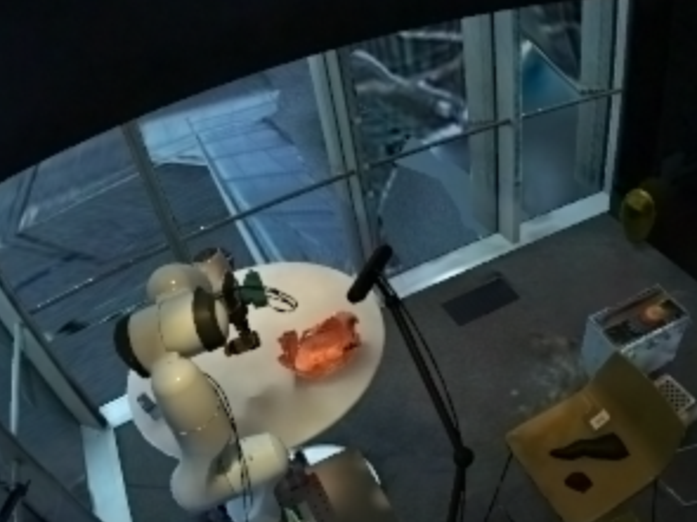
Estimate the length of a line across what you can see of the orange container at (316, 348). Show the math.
Actual span ~ 26.2 cm
Endpoints: (280, 363), (358, 333)
Span in pixels = sqrt((358 - 280)**2 + (363 - 333)**2) = 84 px
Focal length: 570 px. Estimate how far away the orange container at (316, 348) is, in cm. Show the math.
Distance from the camera = focal length * actual span / span in pixels = 570 * 26.2 / 84 = 177.8 cm
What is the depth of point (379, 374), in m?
3.121
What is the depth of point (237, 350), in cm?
160.5
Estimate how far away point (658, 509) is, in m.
2.366
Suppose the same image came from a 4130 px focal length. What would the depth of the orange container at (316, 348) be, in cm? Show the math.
Distance from the camera = focal length * actual span / span in pixels = 4130 * 26.2 / 84 = 1288.2 cm
